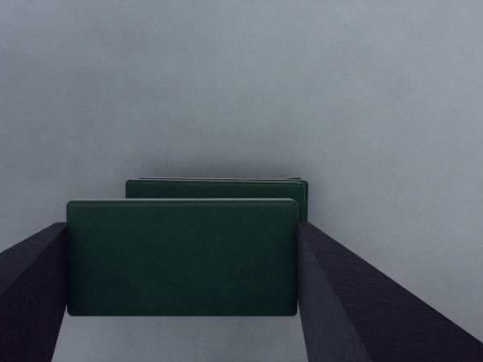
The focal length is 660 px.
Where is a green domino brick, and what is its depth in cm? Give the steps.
Pixel: (151, 258)
Opposite edges: (67, 257), (297, 257)
Apparent size = 297 - 67 = 230 px
Physical size ≈ 4.2 cm
Depth = focal length · physical size / apparent size = 660 · 4.2 / 230 = 12.1 cm
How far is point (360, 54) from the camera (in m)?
0.18
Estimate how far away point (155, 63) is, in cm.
17.6
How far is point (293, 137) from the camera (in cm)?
17.7
